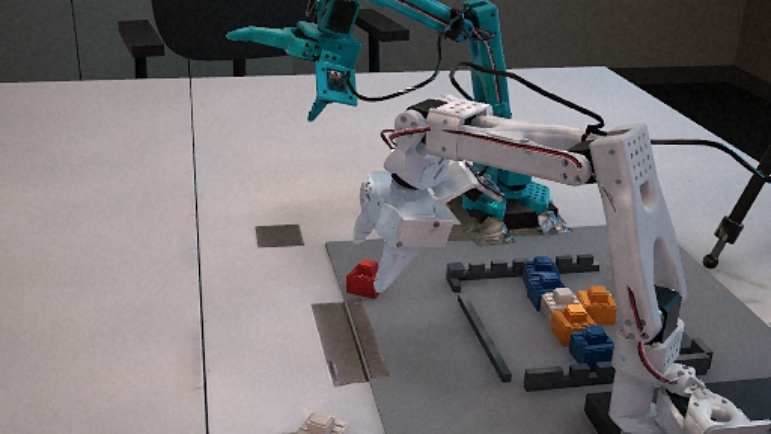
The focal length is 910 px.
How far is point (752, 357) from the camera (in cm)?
83.1
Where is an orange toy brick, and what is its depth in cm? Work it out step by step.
Pixel: (565, 320)
Opposite edges: (554, 334), (584, 310)
Span in pixels = √((584 - 554)² + (334 - 310)²) = 38 px
Physical span ≈ 3.7 cm
Distance = focal length × physical span / span in pixels = 910 × 3.7 / 38 = 88.6 cm
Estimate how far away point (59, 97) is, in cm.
149.8
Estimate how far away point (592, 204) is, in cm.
115.5
